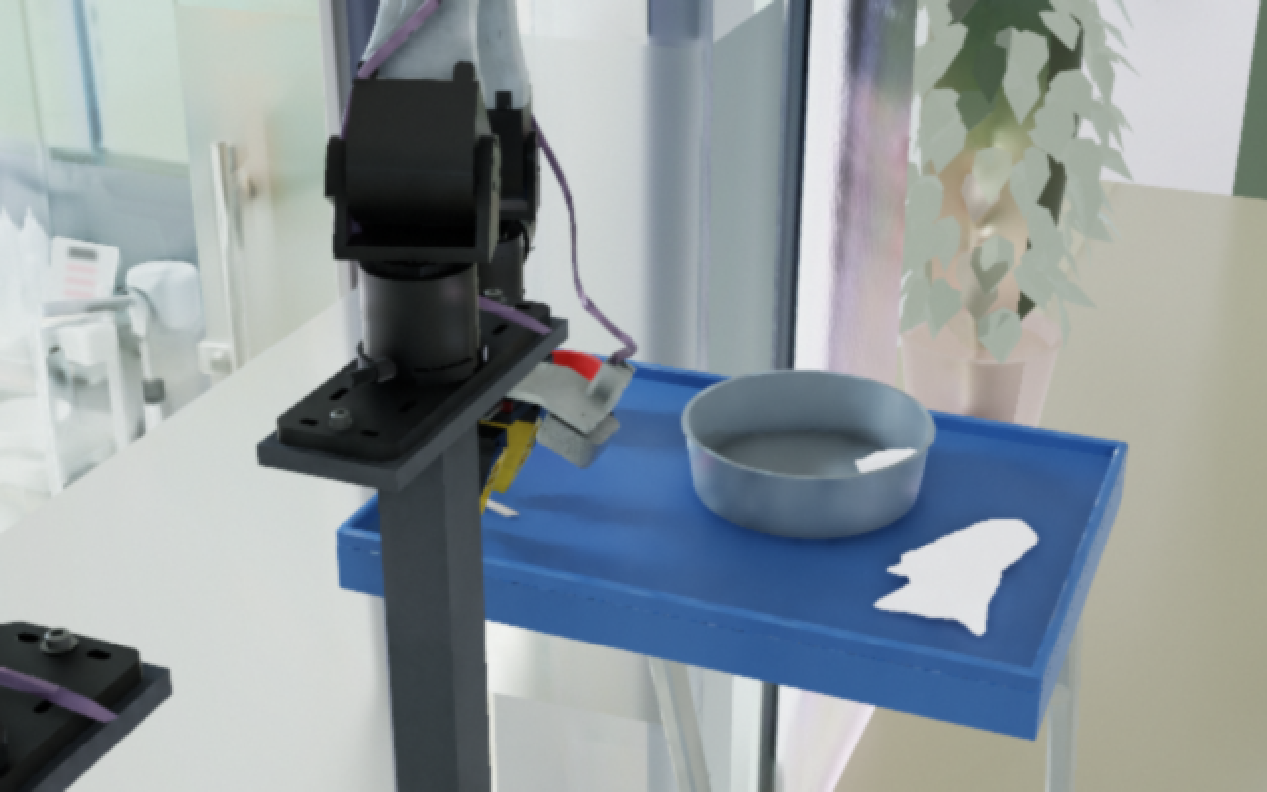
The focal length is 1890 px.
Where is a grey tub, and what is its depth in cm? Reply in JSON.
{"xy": [743, 458], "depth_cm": 139.2}
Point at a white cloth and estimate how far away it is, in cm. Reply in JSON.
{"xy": [935, 569], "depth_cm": 123.7}
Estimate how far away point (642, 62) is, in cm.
248.4
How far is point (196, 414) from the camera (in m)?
1.562
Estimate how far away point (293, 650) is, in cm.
178.0
